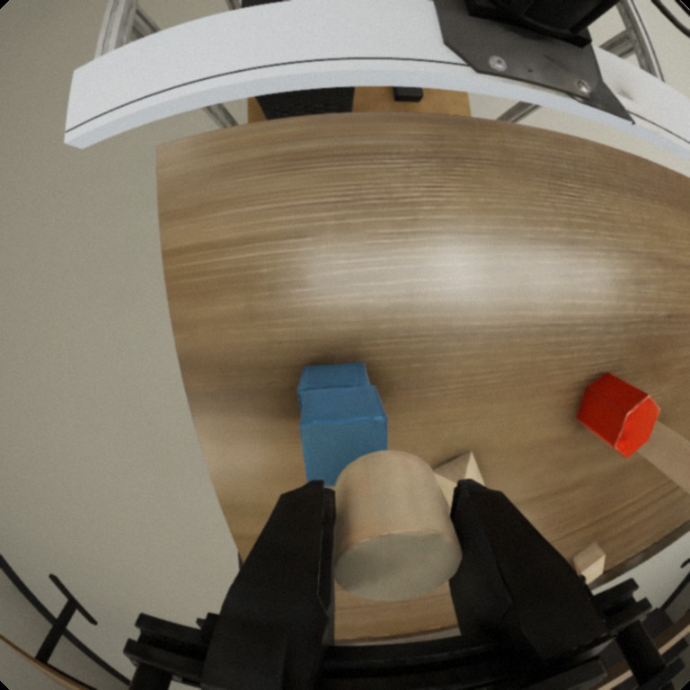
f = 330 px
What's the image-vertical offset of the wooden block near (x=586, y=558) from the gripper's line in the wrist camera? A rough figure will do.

0.19 m down

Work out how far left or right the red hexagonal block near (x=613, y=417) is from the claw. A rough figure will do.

0.14 m to the right

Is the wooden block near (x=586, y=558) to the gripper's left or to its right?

right

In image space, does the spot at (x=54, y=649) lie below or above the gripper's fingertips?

below

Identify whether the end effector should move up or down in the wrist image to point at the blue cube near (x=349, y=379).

up

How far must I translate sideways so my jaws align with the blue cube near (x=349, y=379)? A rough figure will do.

0.01 m to the left

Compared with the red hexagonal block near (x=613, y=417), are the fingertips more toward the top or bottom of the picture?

bottom

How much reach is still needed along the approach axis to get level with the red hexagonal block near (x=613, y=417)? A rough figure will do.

0.06 m

